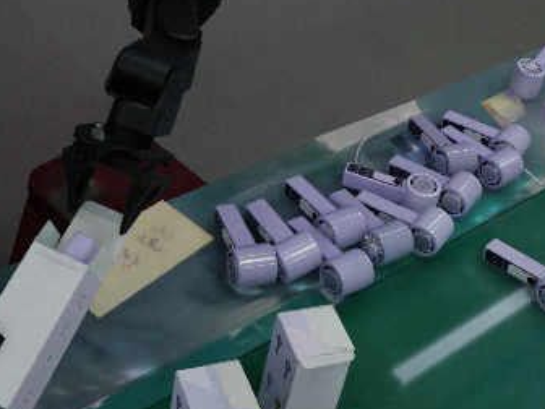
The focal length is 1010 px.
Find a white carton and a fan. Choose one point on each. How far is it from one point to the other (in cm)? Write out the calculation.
White carton: at (41, 330), depth ≈ 105.1 cm
Fan: at (503, 172), depth ≈ 166.7 cm
Offset in the image plane ≈ 61.2 cm
Depth offset = 166.7 - 105.1 = 61.6 cm
Total distance = √(offset in the image plane² + depth offset²) = √(61.2² + 61.6²) = 86.8 cm
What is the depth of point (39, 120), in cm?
277.4
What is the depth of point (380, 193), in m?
1.61
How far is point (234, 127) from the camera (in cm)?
290.1
